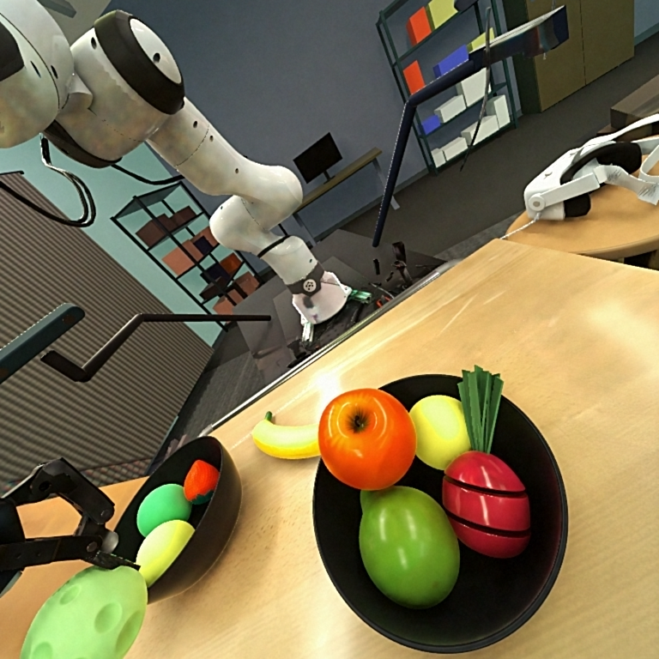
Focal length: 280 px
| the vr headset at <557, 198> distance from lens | 518mm |
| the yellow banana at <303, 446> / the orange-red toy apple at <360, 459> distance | 149mm |
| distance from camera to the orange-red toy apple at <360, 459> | 185mm |
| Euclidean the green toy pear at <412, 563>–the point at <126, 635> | 198mm |
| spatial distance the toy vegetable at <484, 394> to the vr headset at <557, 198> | 537mm |
